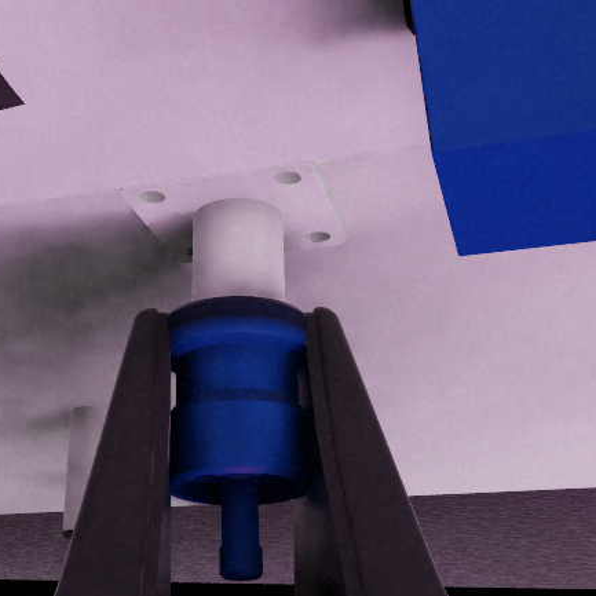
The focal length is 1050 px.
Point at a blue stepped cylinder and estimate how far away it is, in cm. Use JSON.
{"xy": [229, 370], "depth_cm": 8.6}
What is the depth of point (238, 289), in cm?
9.0
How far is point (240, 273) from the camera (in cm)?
9.0
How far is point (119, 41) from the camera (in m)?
0.06
